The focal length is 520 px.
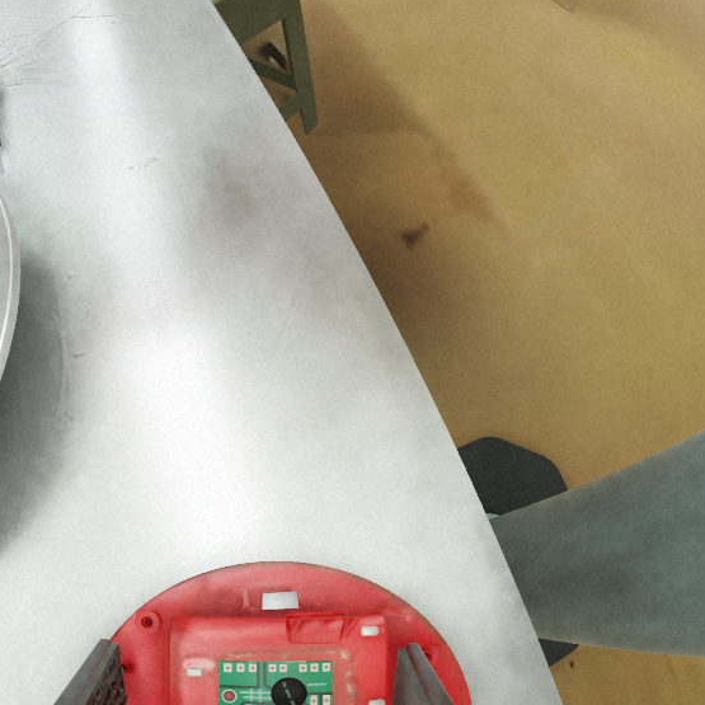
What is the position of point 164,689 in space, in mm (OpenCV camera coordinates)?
(-55, 108, 133)

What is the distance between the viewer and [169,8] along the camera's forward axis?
0.937 feet

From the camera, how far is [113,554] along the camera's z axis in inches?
6.01

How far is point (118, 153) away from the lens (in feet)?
0.73

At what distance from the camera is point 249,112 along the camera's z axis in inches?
9.56

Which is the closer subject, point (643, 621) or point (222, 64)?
point (222, 64)

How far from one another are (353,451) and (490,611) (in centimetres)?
7.5

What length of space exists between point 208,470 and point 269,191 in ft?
0.41

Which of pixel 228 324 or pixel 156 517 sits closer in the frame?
pixel 156 517

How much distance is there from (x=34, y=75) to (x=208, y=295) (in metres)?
0.21

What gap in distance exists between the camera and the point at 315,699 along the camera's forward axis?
0.415 feet

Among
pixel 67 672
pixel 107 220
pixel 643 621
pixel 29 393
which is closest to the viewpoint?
pixel 67 672

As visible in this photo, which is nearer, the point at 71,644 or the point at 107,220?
the point at 71,644

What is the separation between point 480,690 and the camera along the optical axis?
0.486 ft

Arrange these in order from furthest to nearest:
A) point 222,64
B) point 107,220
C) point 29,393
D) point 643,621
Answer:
point 643,621 > point 222,64 > point 107,220 > point 29,393

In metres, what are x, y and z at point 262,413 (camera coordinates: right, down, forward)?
(-0.031, 0.022, 0.180)

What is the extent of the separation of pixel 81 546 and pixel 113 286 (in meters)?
0.10

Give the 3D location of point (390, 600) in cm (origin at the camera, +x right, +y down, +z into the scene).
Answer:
(1.4, 7.9, 15.5)

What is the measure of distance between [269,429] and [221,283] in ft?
0.21

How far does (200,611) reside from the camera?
0.15 m

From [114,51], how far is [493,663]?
1.206ft

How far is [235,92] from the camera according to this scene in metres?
0.25

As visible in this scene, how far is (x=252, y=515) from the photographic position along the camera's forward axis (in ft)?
0.54
